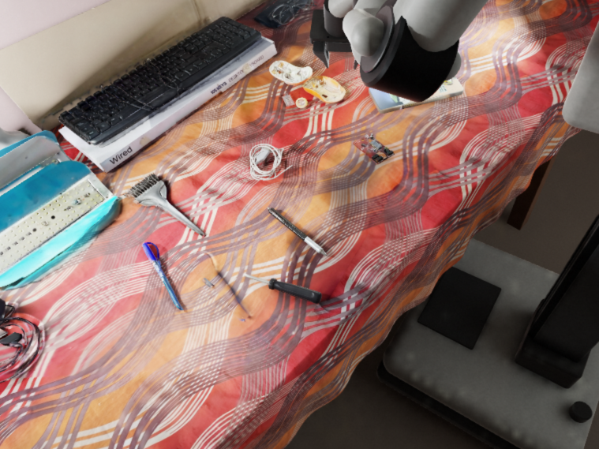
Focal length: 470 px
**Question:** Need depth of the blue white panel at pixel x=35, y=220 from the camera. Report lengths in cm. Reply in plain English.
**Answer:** The camera's distance to the blue white panel at pixel x=35, y=220 comes out to 81.3 cm.

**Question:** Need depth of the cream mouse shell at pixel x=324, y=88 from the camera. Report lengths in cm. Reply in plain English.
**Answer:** The camera's distance to the cream mouse shell at pixel x=324, y=88 comes out to 97.4 cm.

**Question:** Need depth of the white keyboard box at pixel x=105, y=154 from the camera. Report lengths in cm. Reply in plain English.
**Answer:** The camera's distance to the white keyboard box at pixel x=105, y=154 comes out to 89.0 cm.

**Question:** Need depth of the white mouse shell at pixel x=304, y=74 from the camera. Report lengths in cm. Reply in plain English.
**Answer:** The camera's distance to the white mouse shell at pixel x=304, y=74 comes out to 99.3 cm.

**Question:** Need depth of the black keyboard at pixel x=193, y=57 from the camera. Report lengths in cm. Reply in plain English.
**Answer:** The camera's distance to the black keyboard at pixel x=193, y=57 comes out to 101.8 cm.

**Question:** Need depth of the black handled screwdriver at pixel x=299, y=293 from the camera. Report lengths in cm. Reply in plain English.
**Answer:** The camera's distance to the black handled screwdriver at pixel x=299, y=293 comes out to 67.6 cm.

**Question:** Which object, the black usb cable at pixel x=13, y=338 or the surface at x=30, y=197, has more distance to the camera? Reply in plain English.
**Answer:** Seen from the camera, of the black usb cable at pixel x=13, y=338 and the surface at x=30, y=197 the further one is the surface at x=30, y=197.

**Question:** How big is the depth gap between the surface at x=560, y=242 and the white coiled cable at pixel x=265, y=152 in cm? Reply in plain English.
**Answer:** The surface at x=560, y=242 sits deeper in the scene than the white coiled cable at pixel x=265, y=152, by 68.4 cm.

